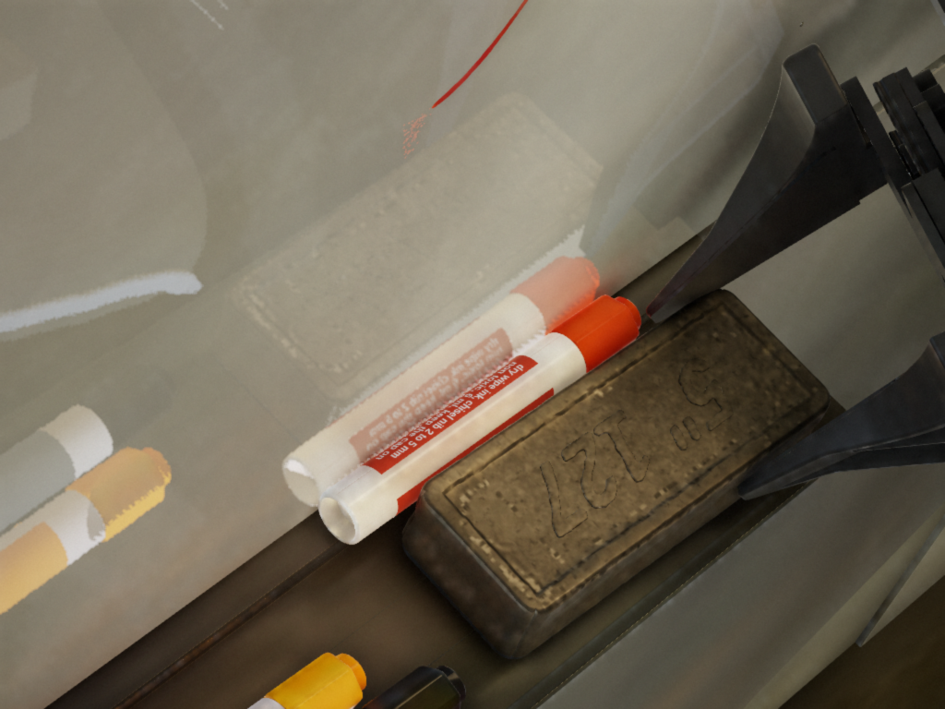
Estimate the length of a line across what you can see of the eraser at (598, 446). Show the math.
Actual size ~ 5.6 cm
Endpoints: (558, 391), (672, 548)
Size in the image = sqrt((672 - 558)**2 + (548 - 391)**2) = 194 px
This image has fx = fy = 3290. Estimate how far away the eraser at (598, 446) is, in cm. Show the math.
Depth = focal length * actual size / size in the image = 3290 * 5.6 / 194 = 95.0 cm
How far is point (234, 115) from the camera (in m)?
0.66
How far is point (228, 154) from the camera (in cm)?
67.1
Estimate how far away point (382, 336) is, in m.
0.84
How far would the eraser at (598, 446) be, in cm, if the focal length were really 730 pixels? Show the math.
Depth = focal length * actual size / size in the image = 730 * 5.6 / 194 = 21.1 cm
